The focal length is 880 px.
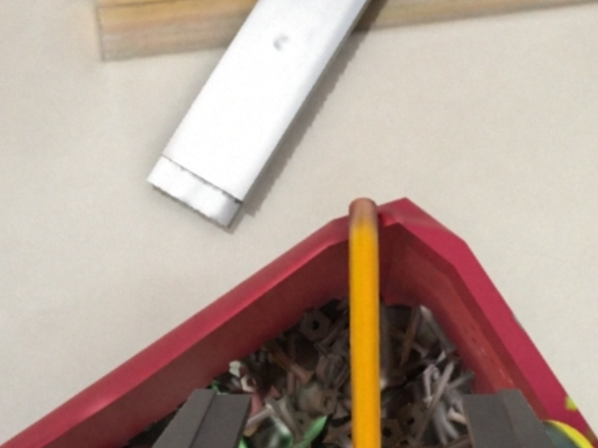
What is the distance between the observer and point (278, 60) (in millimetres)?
308

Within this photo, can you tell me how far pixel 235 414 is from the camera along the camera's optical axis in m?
0.18

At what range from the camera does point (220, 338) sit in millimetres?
242

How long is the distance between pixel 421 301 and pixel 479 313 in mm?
40

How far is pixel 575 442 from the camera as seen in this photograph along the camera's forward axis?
0.21 metres

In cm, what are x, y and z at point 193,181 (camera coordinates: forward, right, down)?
(30.9, -3.6, -1.5)

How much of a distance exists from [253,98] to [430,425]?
0.413 ft

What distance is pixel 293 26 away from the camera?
12.21 inches

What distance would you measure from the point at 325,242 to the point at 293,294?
22 millimetres

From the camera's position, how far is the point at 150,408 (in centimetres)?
25.4

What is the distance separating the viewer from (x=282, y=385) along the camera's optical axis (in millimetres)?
267

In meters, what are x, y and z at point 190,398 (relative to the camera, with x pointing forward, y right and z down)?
(0.183, -0.022, 0.036)

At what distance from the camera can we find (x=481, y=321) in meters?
0.23
